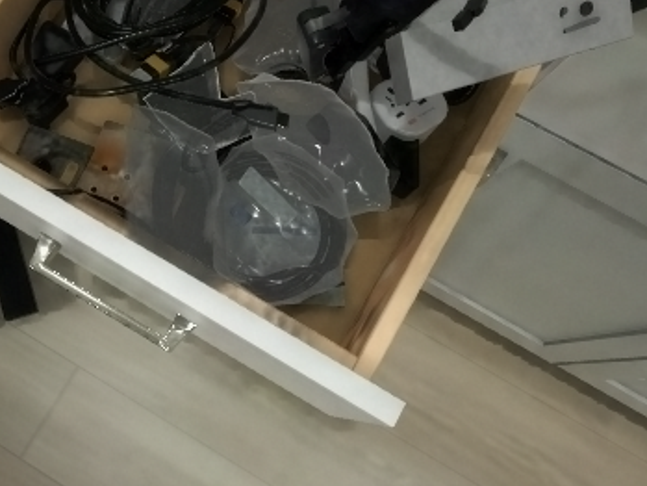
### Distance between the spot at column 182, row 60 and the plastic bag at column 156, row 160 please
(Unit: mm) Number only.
124

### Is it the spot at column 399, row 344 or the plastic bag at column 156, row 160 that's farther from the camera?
spot at column 399, row 344

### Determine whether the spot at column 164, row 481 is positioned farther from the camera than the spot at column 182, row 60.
yep

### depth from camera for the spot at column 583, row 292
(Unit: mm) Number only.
943

